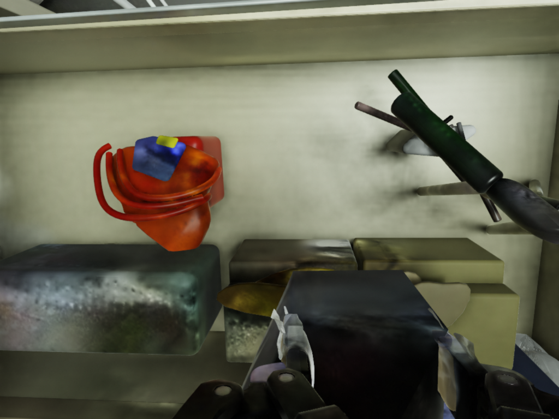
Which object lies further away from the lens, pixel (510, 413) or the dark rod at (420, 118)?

dark rod at (420, 118)

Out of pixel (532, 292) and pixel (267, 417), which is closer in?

pixel (267, 417)

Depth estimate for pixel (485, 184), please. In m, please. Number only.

0.210

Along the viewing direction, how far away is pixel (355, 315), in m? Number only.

0.160

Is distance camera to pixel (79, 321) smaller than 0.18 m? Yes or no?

no

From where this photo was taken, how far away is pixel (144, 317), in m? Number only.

0.353

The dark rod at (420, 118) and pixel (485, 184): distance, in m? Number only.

0.054

